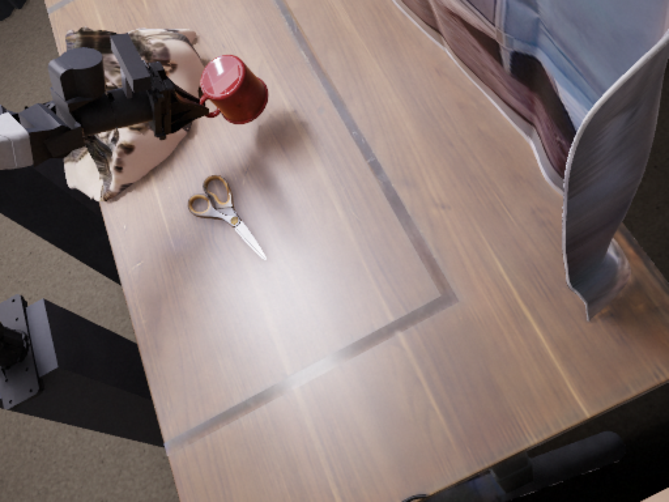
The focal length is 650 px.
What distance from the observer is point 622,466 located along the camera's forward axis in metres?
1.57

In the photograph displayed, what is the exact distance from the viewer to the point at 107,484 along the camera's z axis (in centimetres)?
193.0

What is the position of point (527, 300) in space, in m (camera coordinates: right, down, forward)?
(0.270, 0.069, 0.918)

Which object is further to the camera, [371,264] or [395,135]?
[395,135]

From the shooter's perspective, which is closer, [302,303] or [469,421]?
[469,421]

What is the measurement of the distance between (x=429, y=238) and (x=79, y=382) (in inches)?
26.57

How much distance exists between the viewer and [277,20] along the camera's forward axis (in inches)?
49.78

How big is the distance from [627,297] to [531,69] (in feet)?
1.08

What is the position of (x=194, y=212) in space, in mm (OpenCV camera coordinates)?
(-242, -66, 1126)

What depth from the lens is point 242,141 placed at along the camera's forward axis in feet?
3.84

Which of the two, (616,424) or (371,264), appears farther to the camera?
(616,424)

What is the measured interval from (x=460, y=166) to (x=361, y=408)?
0.40 metres

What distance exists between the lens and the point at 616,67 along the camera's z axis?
62.6 cm

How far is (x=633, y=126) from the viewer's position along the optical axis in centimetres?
51.3

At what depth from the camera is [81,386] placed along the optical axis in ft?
3.89

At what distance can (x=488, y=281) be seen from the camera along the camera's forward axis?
94.4 cm

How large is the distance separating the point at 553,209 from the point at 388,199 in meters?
0.25
